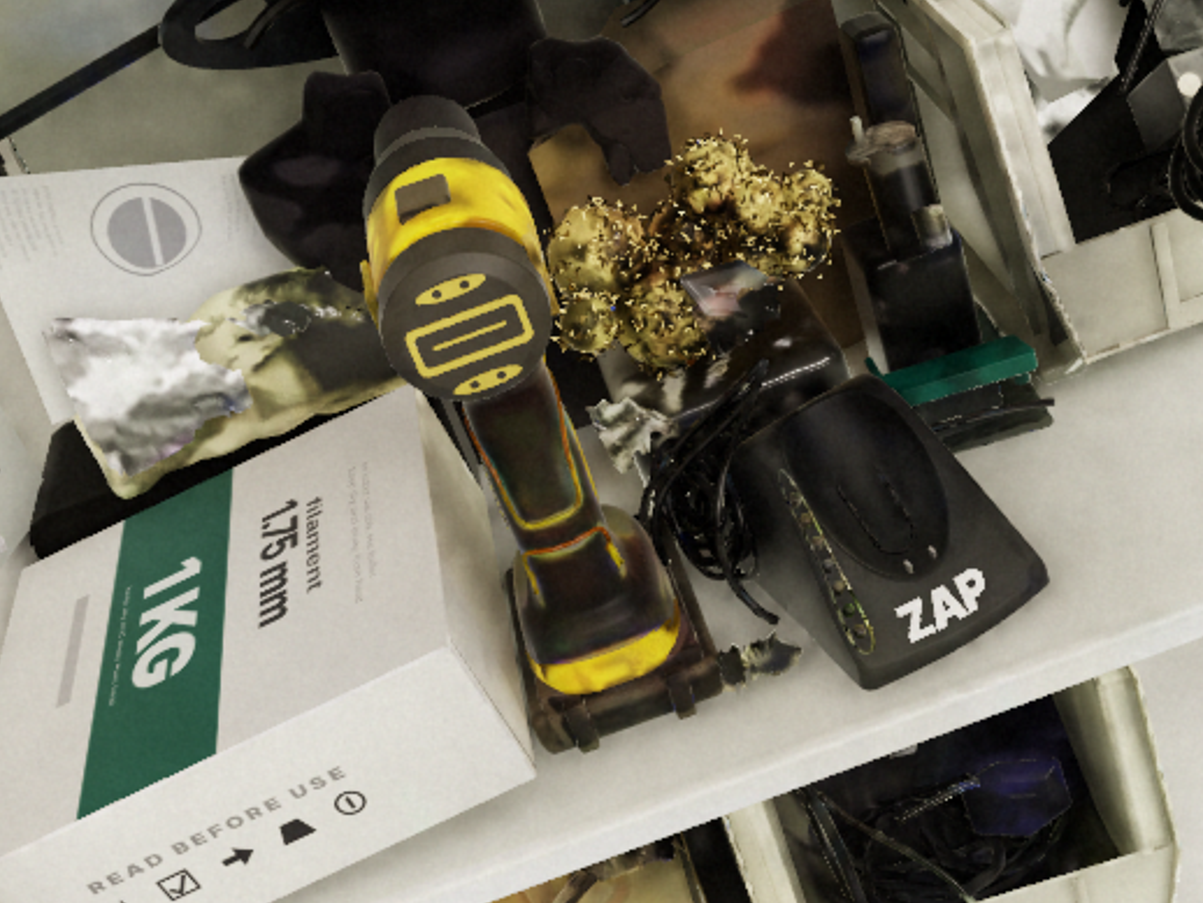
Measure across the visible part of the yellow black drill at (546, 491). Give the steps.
Actual span ≈ 25.3 cm
Opposite edges: (395, 104), (638, 724)
Apparent span = √((638 - 395)² + (724 - 104)²) = 666 px
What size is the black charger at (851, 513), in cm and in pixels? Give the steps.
Actual span ≈ 11.2 cm
Opposite edges: (774, 422), (963, 646)
Apparent span = √((963 - 774)² + (646 - 422)²) = 293 px
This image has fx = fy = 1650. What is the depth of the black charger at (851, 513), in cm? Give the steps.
Depth = focal length · actual span / apparent span = 1650 · 11.2 / 293 = 63.1 cm
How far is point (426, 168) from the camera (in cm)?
56.3
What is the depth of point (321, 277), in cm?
71.7
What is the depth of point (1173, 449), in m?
0.688
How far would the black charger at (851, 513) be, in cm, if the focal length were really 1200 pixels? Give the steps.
Depth = focal length · actual span / apparent span = 1200 · 11.2 / 293 = 45.9 cm
